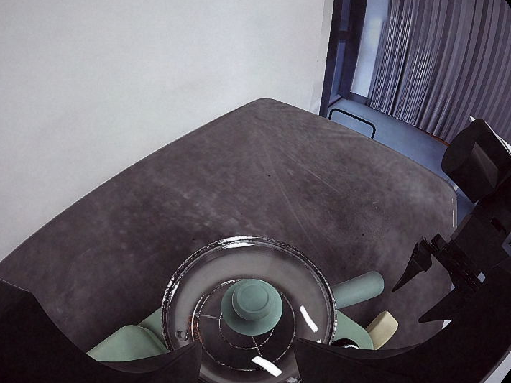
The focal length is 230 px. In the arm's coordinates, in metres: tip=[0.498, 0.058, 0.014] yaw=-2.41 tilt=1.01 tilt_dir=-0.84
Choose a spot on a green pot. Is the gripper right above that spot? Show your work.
Green pot: at (354, 288)
Where the gripper would land: (245, 352)
Error right in the image ≈ 0.121 m
Error up in the image ≈ 0.057 m
Image right, in the arm's axes = (cos(yaw), sin(yaw)) = (cos(-2.41), sin(-2.41)) = (-0.744, -0.668)
Image up, in the arm's axes = (-sin(yaw), cos(yaw)) = (0.668, -0.744)
Move = error right × image right + error up × image up = 0.121 × (-0.744, -0.668) + 0.057 × (0.668, -0.744) = (-0.052, -0.123) m
Target = tip + move = (0.498, 0.058) + (-0.052, -0.123) = (0.446, -0.065) m
Length of the move = √((-0.052)² + (-0.123)²) = 0.134 m
Lined up (within 0.02 m)? 0.134 ≥ 0.02, so no
